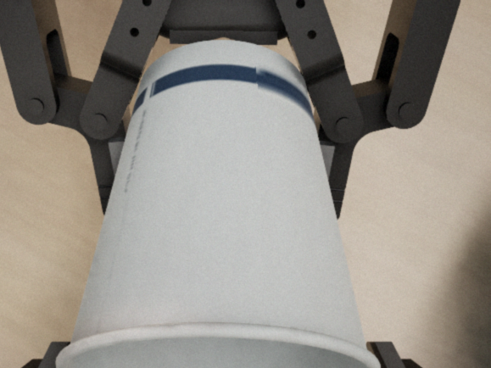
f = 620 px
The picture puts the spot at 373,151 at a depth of 33.7cm.
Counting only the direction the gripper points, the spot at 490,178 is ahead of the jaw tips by 15.6cm.
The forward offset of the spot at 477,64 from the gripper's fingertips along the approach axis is 18.0cm.
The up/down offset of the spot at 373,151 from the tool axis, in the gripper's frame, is 3.0cm up.
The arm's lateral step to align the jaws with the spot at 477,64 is 14.1cm to the right.
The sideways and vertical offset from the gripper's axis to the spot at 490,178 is 14.6cm to the right and 1.6cm up.
